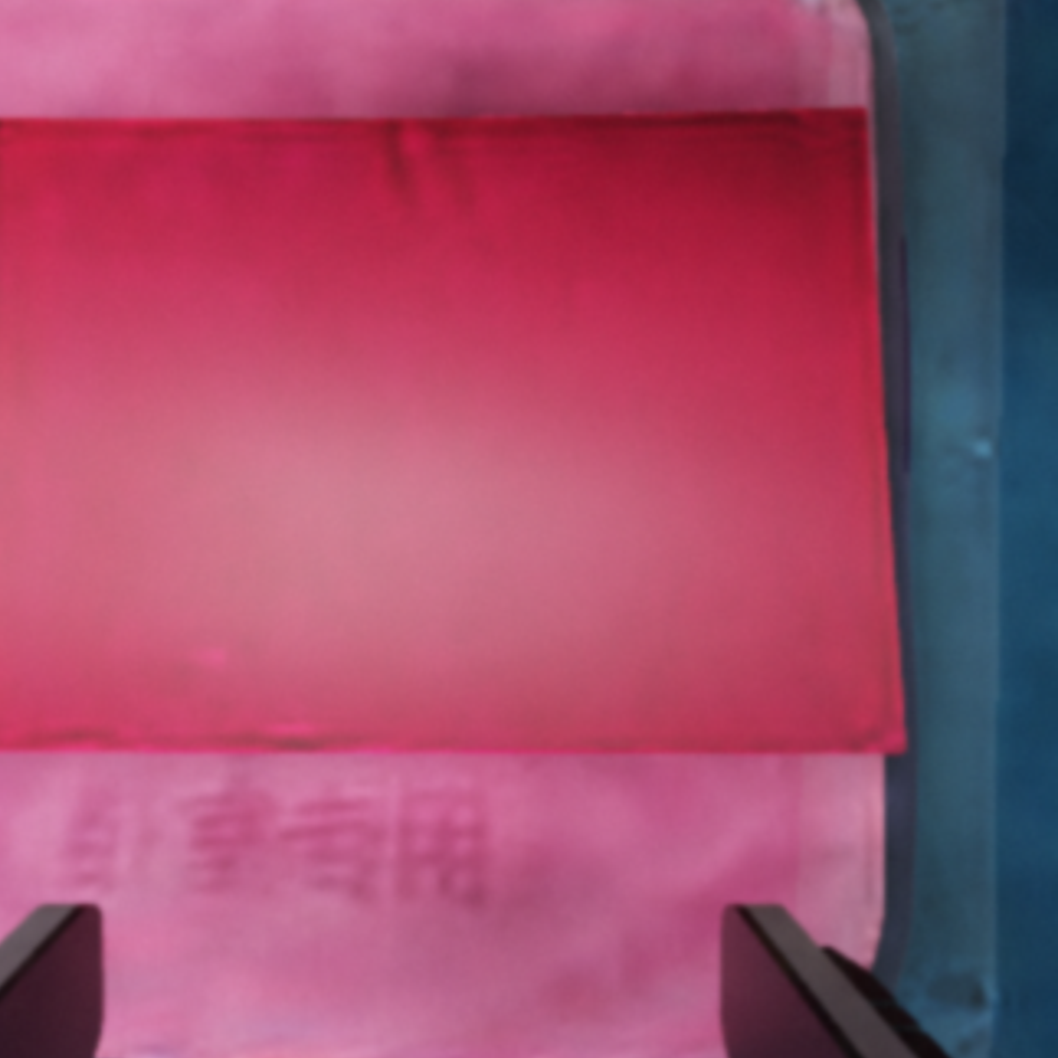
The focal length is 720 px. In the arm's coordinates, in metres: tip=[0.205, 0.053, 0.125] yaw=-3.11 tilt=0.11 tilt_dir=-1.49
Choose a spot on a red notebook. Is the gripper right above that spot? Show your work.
Red notebook: at (204, 335)
Going straight down, the gripper lands at: (426, 806)
Error right in the picture ~ -0.054 m
Error up in the picture ~ 0.114 m
Picture right, in the arm's axes = (cos(yaw), sin(yaw)) = (cos(-3.11), sin(-3.11)) = (-1.000, -0.032)
Picture up, in the arm's axes = (-sin(yaw), cos(yaw)) = (0.032, -1.000)
Move = error right * picture right + error up * picture up = -0.054 * (-1.000, -0.032) + 0.114 * (0.032, -1.000) = (0.058, -0.112) m
Goal = tip + move = (0.205, 0.053) + (0.058, -0.112) = (0.263, -0.059) m
Length of the move = sqrt(0.058**2 + (-0.112)**2) = 0.126 m
Lined up (within 0.02 m)? 0.126 >= 0.02, so no
